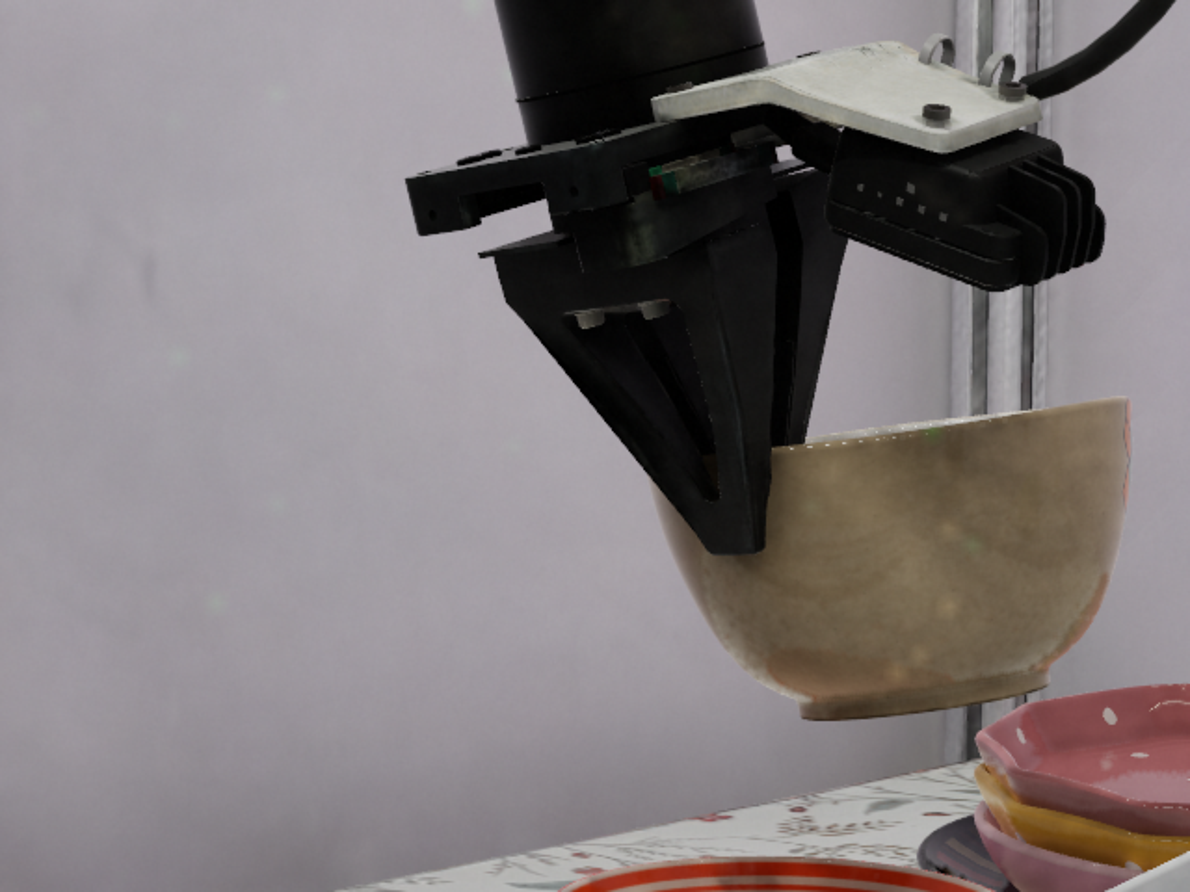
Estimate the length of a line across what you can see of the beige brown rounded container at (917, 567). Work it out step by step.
Actual span ≈ 10.0 cm
Endpoints: (691, 597), (1120, 541)
Apparent span = √((1120 − 691)² + (597 − 541)²) = 433 px
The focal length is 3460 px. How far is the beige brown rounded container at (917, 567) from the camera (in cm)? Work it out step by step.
Distance = focal length × actual span ÷ apparent span = 3460 × 10.0 ÷ 433 = 79.9 cm
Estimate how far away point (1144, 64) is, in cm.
140.9
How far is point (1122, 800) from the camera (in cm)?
97.1
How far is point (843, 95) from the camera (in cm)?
71.9
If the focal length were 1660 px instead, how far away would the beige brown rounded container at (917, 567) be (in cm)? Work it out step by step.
Distance = focal length × actual span ÷ apparent span = 1660 × 10.0 ÷ 433 = 38.3 cm
